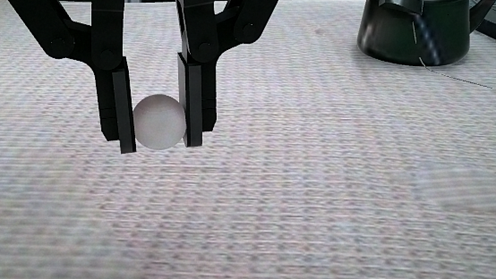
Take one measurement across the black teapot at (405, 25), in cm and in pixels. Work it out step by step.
Real size: about 10.0 cm
Opposite edges: (360, 24), (475, 28)
Size in the image = sqrt((475 - 360)^2 + (28 - 24)^2) = 115 px
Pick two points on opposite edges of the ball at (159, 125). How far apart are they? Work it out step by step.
Real size: about 2.4 cm
Opposite edges: (156, 93), (162, 150)
Size in the image = sqrt((162 - 156)^2 + (150 - 93)^2) = 57 px
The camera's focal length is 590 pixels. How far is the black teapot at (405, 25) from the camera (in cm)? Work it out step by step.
Distance from the camera = focal length * real size / size in the image = 590 * 10.0 / 115 = 51.3 cm
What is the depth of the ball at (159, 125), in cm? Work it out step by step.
Distance from the camera = focal length * real size / size in the image = 590 * 2.4 / 57 = 24.8 cm
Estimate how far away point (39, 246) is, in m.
0.269
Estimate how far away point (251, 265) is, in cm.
25.5
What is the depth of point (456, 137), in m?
0.366
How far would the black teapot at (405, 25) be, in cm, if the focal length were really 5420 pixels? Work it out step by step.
Distance from the camera = focal length * real size / size in the image = 5420 * 10.0 / 115 = 471.3 cm
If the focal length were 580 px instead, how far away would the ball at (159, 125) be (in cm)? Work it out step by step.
Distance from the camera = focal length * real size / size in the image = 580 * 2.4 / 57 = 24.4 cm
